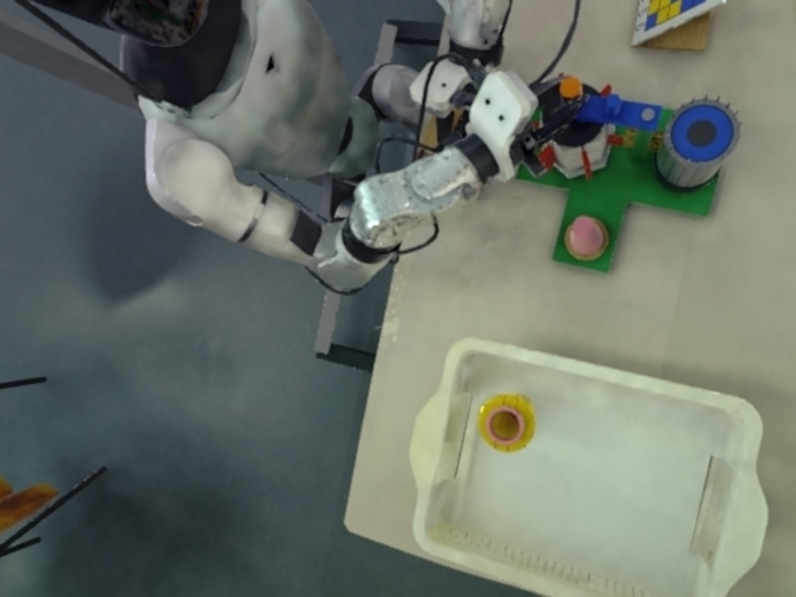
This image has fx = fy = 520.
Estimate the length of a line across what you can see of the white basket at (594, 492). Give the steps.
Actual size ≈ 40.5 cm
Edges: (410, 442), (766, 524)
Size in pixels = √((766 - 410)² + (524 - 442)²) = 365 px
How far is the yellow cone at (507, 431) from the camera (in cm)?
58.2
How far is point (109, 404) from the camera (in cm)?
188.6
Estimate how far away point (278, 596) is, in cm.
169.9
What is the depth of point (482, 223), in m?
0.74
